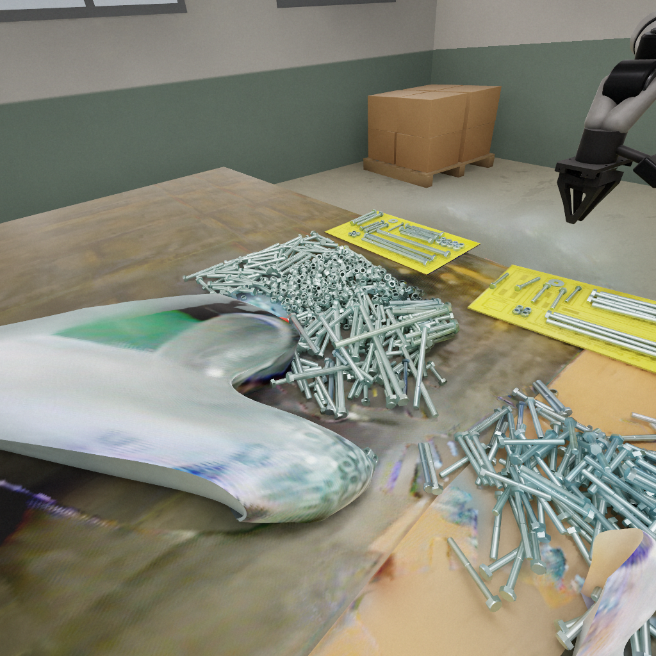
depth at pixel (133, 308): 0.684 metres.
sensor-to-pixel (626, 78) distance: 0.511 metres.
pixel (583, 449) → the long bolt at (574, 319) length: 0.303 metres.
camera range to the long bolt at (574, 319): 0.665 metres.
